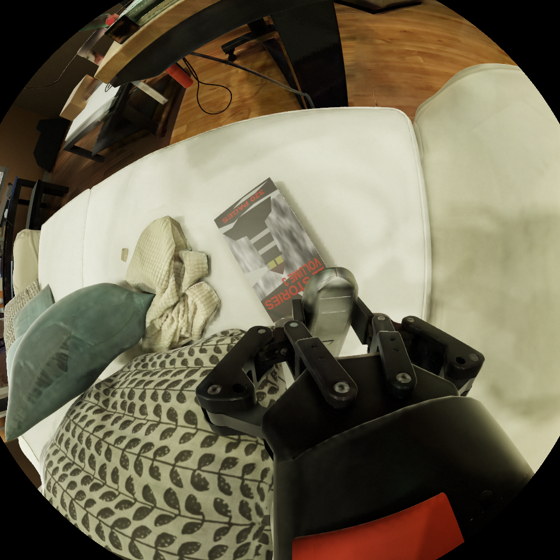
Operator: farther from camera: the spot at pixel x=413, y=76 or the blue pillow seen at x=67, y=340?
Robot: spot at pixel x=413, y=76
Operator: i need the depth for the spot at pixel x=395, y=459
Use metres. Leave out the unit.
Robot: 0.027
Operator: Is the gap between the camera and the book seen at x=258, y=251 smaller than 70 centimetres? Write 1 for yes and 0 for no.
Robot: 1
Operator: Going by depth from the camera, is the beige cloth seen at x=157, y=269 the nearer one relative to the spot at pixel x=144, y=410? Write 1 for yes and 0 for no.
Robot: 0
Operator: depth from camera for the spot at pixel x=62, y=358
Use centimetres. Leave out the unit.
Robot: 19.0
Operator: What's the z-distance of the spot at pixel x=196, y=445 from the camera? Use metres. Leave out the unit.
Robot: 0.148
